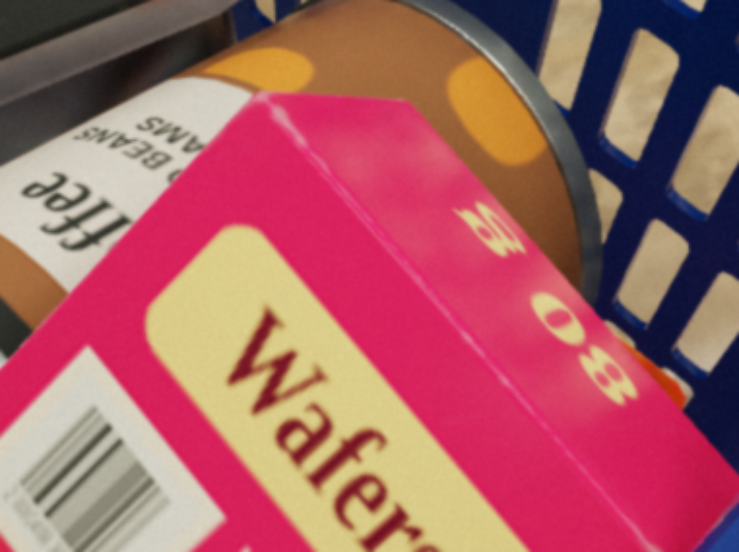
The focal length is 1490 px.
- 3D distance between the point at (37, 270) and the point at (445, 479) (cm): 6.3
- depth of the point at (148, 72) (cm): 29.8
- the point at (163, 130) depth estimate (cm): 20.5
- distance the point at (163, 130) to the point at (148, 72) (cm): 9.7
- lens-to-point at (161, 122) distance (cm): 20.7
